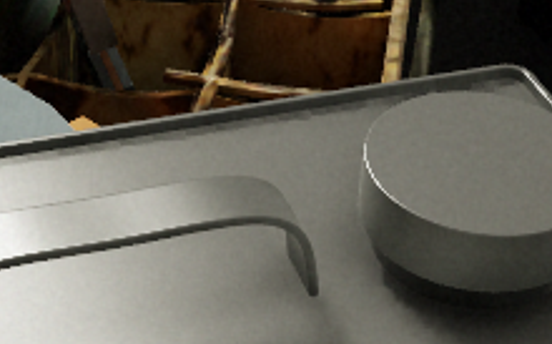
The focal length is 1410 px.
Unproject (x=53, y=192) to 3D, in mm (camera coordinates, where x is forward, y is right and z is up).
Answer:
(297, -46, -4)

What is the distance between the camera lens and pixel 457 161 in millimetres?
277

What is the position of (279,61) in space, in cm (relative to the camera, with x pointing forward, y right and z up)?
(63.2, 0.2, 5.0)

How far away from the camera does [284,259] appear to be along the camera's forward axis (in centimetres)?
28.3

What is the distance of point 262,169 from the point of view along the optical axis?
30.6 cm

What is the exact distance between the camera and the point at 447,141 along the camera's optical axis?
0.926ft

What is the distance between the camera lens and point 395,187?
270 millimetres

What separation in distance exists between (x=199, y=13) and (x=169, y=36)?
0.019m

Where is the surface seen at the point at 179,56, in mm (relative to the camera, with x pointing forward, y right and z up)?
(635, -43, 52)

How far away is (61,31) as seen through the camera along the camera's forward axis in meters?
0.604

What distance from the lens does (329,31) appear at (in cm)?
62.0

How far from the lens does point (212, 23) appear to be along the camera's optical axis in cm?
62.3

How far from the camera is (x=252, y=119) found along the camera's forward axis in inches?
12.65
